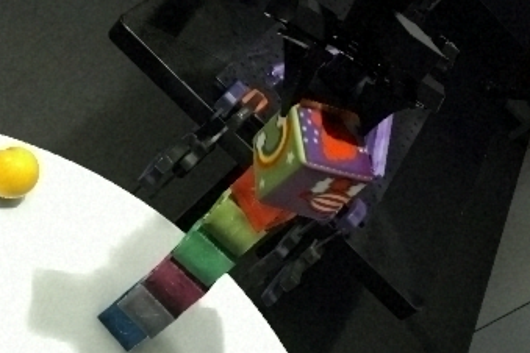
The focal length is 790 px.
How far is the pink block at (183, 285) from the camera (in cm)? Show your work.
Real span ≈ 5.6 cm
Edge pixels: (159, 263), (199, 299)
Span in the image = sqrt((199 - 159)^2 + (299 - 263)^2) = 54 px
Distance from the camera = focal length * real span / span in the image = 790 * 5.6 / 54 = 81.9 cm
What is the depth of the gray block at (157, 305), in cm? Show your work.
Real span ≈ 5.6 cm
Edge pixels: (136, 284), (173, 321)
Span in the image = sqrt((173 - 136)^2 + (321 - 284)^2) = 52 px
Distance from the camera = focal length * real span / span in the image = 790 * 5.6 / 52 = 85.1 cm
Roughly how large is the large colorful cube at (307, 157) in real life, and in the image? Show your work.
Real span ≈ 11.6 cm
Edge pixels: (253, 143), (371, 175)
Span in the image = sqrt((371 - 253)^2 + (175 - 143)^2) = 122 px
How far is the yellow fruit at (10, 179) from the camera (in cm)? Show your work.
Real span ≈ 5.7 cm
Edge pixels: (10, 146), (10, 198)
Span in the image = 198 - 146 = 52 px
Distance from the camera = focal length * real span / span in the image = 790 * 5.7 / 52 = 86.6 cm
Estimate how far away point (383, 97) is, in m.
0.74
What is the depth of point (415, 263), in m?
1.20
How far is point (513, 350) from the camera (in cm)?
228.6
